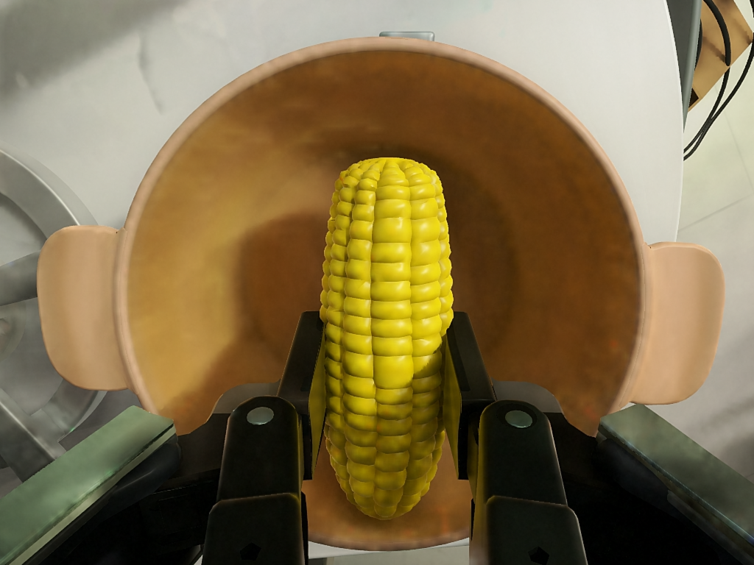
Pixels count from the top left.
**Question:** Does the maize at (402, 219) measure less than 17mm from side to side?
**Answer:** No.

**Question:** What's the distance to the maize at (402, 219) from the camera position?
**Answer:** 111mm.

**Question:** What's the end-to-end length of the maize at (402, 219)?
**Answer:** 85mm.

